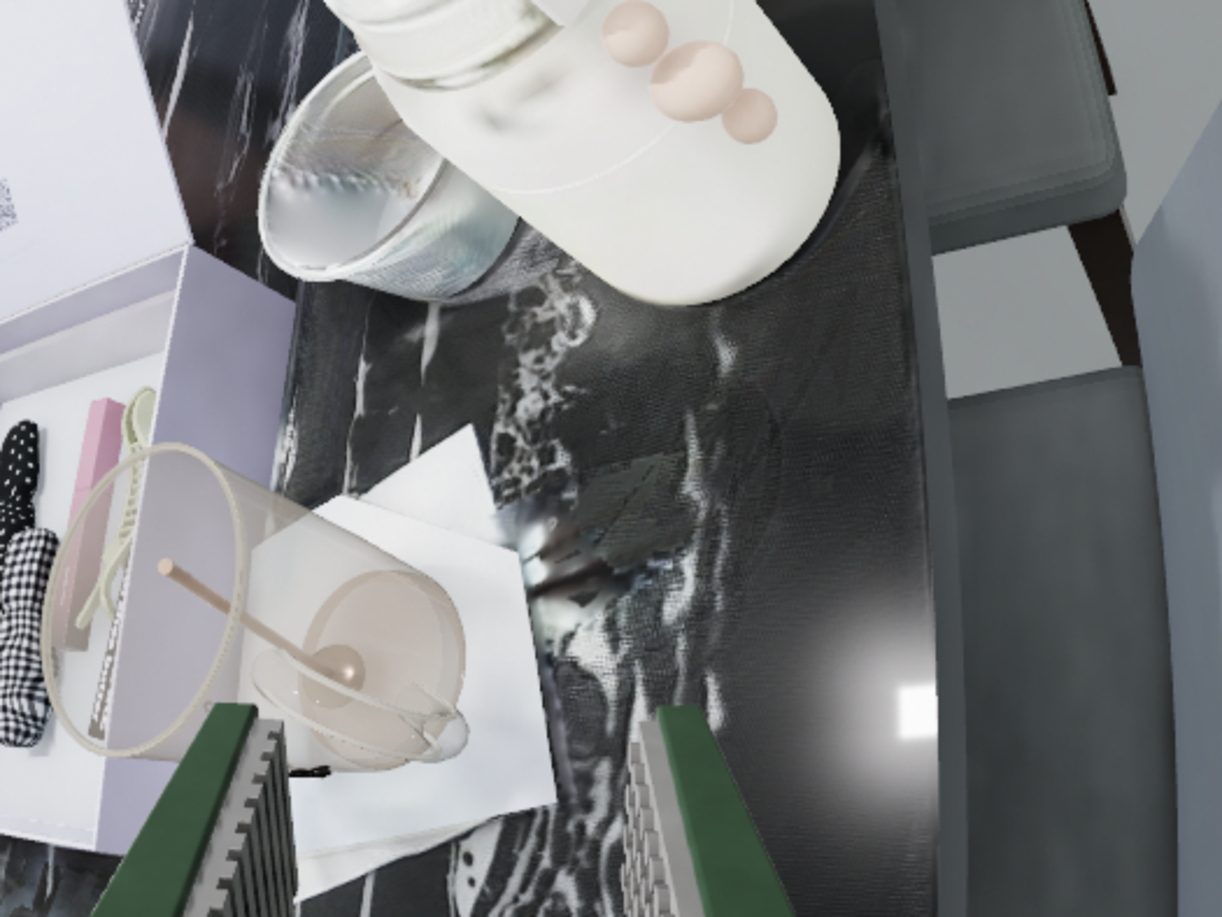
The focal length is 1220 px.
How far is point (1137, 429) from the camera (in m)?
0.548
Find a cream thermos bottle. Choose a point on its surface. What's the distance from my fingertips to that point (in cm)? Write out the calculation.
Where the fingertips would meet: at (456, 813), depth ≈ 12.4 cm
Cream thermos bottle: at (629, 164), depth ≈ 30.0 cm
Forward = object depth - fingertip depth = 30.0 - 12.4 = 17.6 cm
Right of the fingertips ≈ 3.7 cm
Down from the fingertips ≈ -10.6 cm
Straight-line distance = sqrt(forward^2 + right^2 + down^2) = sqrt(17.6^2 + 3.7^2 + (-10.6)^2) = 20.9 cm
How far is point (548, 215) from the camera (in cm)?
32.7
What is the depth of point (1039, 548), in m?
0.560
